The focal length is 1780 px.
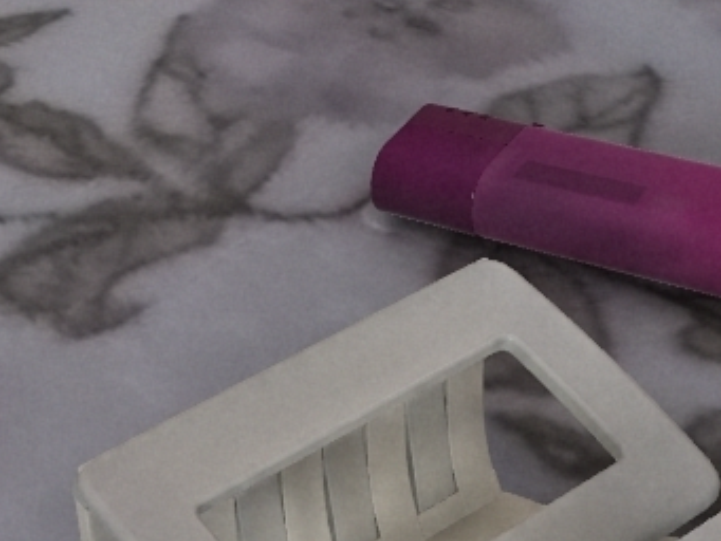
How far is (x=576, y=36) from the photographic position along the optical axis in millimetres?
294

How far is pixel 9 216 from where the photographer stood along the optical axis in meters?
0.26

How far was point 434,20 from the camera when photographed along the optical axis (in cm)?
30.0

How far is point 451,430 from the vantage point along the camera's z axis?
19.1cm

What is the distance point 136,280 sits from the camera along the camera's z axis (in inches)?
9.49

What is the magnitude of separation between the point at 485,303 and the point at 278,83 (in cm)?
11.7

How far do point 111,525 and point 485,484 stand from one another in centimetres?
5.5

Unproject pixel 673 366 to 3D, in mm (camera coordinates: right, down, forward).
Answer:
(38, 12, 221)

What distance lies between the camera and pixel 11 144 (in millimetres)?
273

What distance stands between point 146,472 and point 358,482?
33 mm

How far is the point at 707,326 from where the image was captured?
0.23 meters

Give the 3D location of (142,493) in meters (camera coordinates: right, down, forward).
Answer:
(-0.019, 0.020, 0.155)

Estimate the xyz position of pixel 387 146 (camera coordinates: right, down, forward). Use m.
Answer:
(0.004, -0.017, 0.246)

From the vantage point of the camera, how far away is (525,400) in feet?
0.71

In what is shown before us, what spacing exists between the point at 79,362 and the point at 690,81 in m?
0.11

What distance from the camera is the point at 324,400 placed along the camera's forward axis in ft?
0.54
